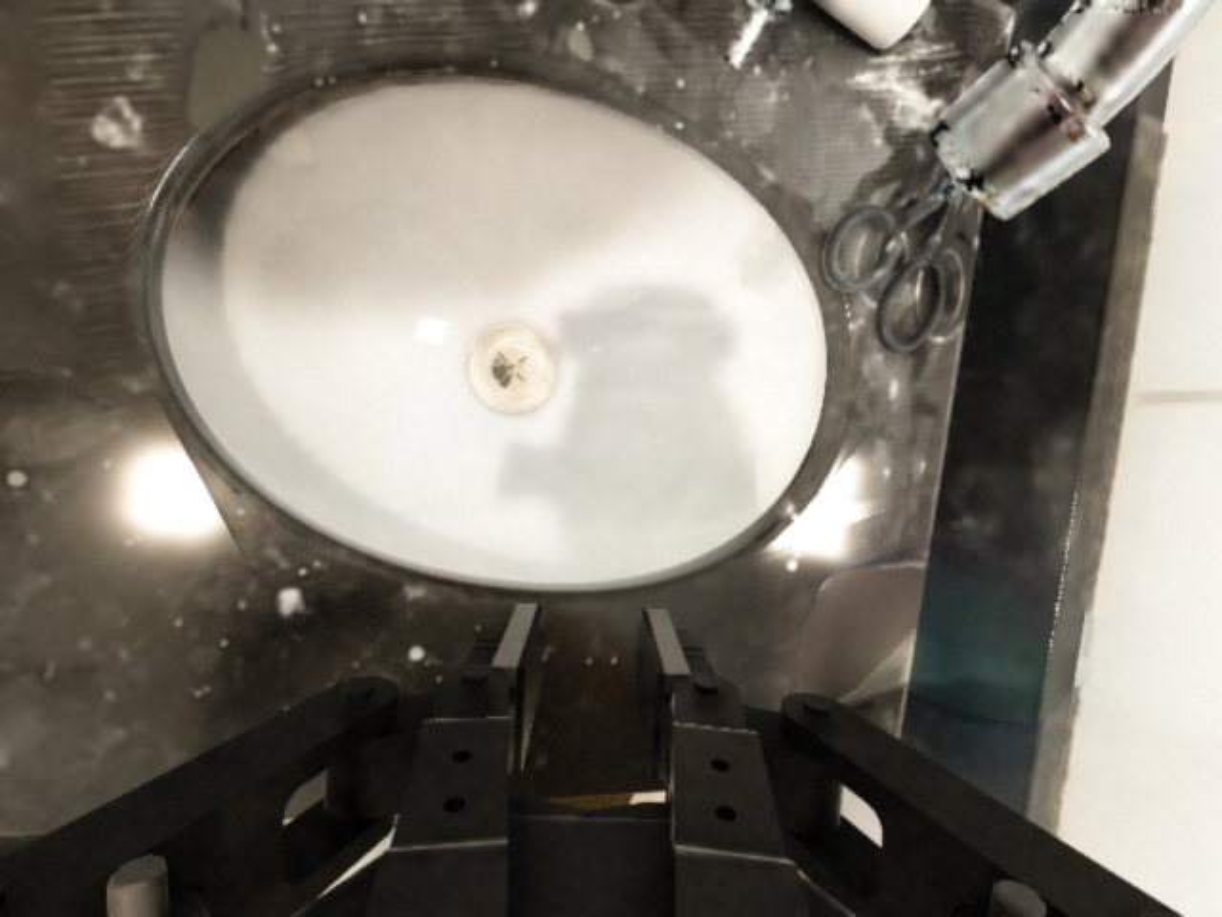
10 cm wide hole, the sink drain fitting pass or not
1: No 2: Yes

2

Is the scissors or the chrome tap the nearer one?
1: the chrome tap 2: the scissors

1

What's the distance to the sink drain fitting from the camera position?
1: 39 cm 2: 65 cm 3: 24 cm

1

